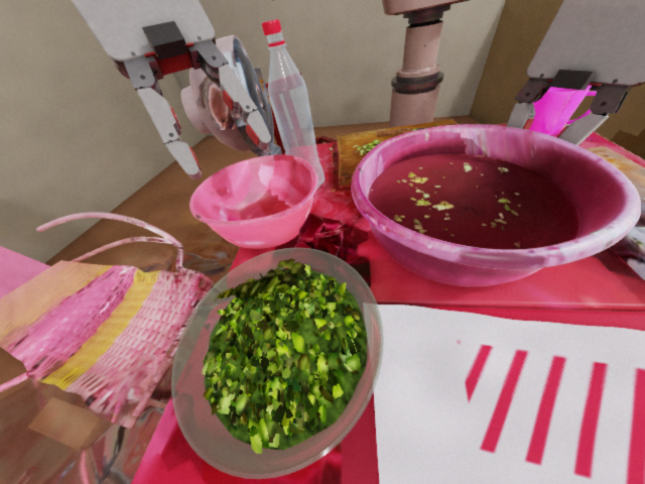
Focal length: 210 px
| deeper of the clear plastic bottle seen at [291, 121] and the pink plastic bowl seen at [246, 190] | The pink plastic bowl |
| the spot at pixel [111, 269] distance from viewpoint | 95.7 centimeters |
| the spot at pixel [319, 243] z distance from camera | 37.6 centimeters |
| deeper object, the chopped greens seen at [277, 351] vs the spot at pixel [416, 174] | The spot at pixel [416, 174] |
